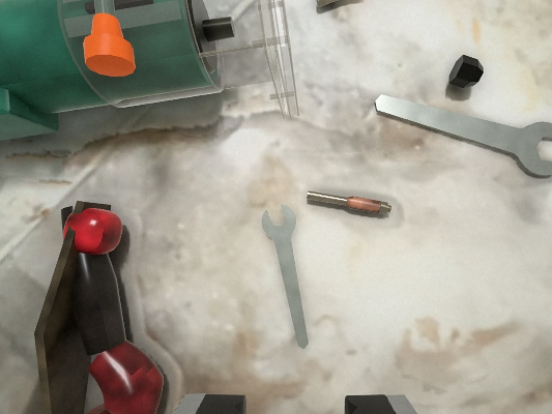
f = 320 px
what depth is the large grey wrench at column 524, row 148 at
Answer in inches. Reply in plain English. The range from the camera to the large grey wrench at column 524, row 148 is 8.7 inches.
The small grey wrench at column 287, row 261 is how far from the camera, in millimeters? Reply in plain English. The small grey wrench at column 287, row 261 has a depth from the camera of 227 millimeters.
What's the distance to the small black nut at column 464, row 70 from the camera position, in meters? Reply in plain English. From the lens, the small black nut at column 464, row 70 is about 0.213 meters away.
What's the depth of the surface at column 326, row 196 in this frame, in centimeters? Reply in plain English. The distance from the camera to the surface at column 326, row 196 is 22.3 centimeters.
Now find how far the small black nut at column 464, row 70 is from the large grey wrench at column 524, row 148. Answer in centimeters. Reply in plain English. From the large grey wrench at column 524, row 148 to the small black nut at column 464, row 70 it is 7.3 centimeters.
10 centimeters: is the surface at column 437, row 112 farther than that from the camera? Yes.
